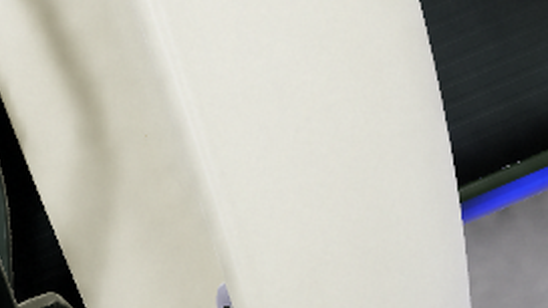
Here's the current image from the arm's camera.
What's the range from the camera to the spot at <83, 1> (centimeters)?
23.3 centimeters

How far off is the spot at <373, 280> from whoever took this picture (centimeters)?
7.1 centimeters

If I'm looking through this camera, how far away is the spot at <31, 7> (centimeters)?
24.1 centimeters

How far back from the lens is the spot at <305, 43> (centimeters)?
6.5 centimeters

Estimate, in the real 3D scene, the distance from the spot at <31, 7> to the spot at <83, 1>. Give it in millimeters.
14 millimeters

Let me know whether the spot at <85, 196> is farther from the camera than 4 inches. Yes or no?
yes

